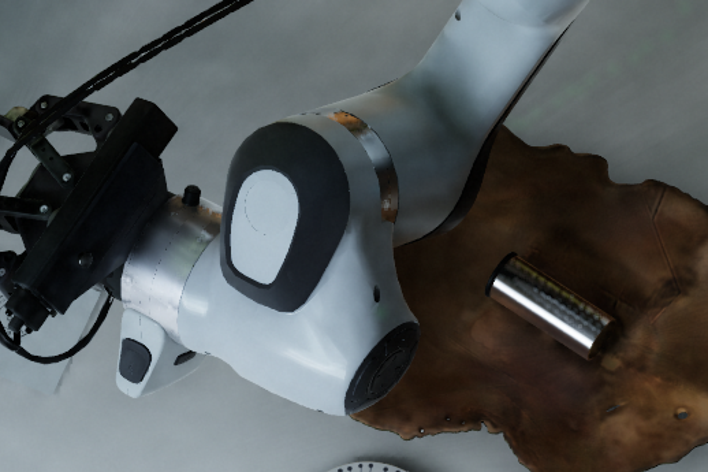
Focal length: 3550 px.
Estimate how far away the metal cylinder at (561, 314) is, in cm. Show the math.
Actual size ≈ 8.6 cm
Edge pixels: (493, 269), (605, 343)
Size in pixels = √((605 - 493)² + (343 - 269)²) = 134 px
Distance = focal length · actual size / size in pixels = 3550 · 8.6 / 134 = 227.8 cm
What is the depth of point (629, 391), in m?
2.271
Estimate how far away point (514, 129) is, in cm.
237.4
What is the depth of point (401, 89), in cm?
217.8
